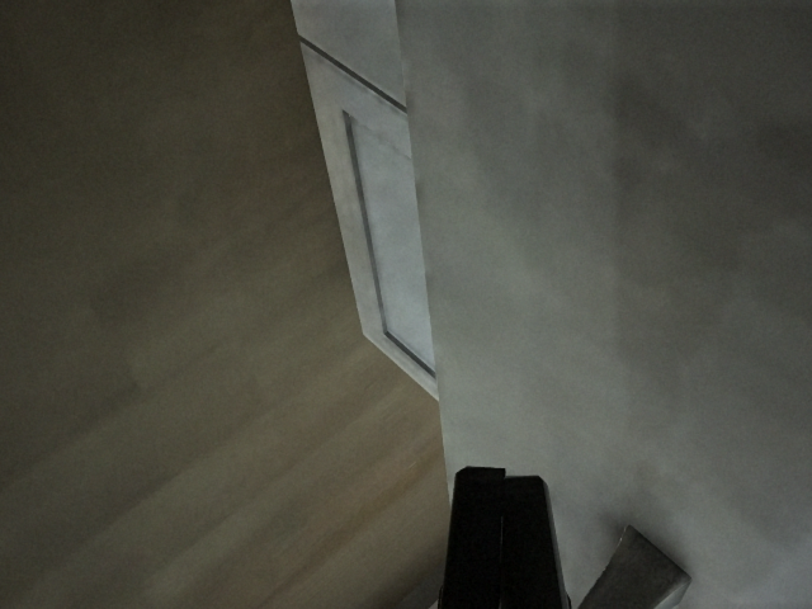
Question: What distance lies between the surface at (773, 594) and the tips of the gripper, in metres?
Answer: 0.071 m.

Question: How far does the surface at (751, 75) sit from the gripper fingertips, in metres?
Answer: 0.072 m.

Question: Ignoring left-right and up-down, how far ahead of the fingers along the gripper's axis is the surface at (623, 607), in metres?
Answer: 0.026 m.

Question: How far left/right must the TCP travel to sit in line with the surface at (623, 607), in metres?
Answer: Right by 0.029 m.

